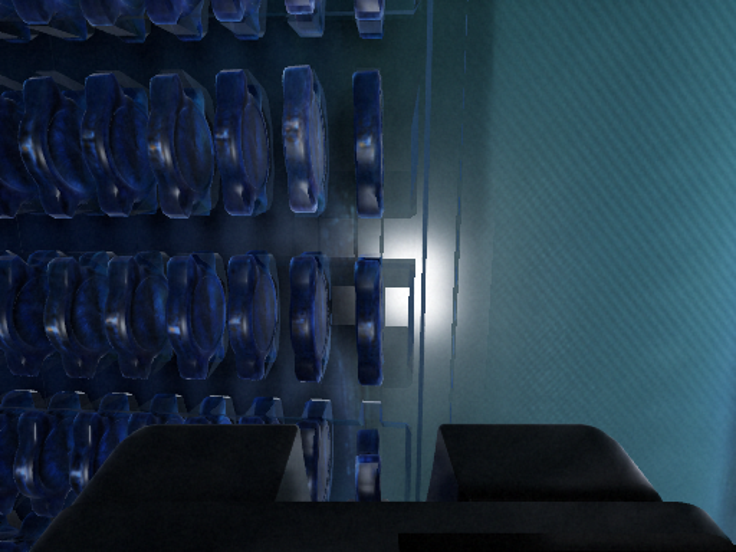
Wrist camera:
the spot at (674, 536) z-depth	1.4 in.
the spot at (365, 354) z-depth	5.5 in.
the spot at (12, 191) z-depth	5.6 in.
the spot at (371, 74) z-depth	5.0 in.
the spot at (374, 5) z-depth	4.8 in.
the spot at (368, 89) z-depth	5.0 in.
